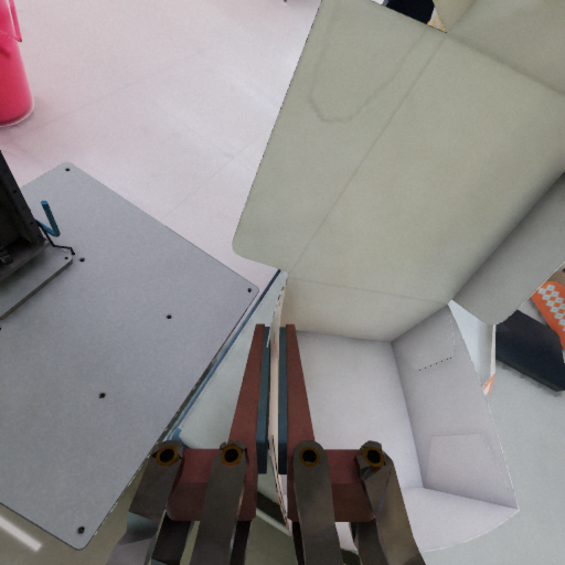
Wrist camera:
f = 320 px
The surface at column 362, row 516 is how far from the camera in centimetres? That's 9.7 cm.
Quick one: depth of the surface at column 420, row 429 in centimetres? The camera is 18.6 cm from the surface at column 420, row 429.
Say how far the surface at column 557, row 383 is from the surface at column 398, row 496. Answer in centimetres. I get 35.5 cm.
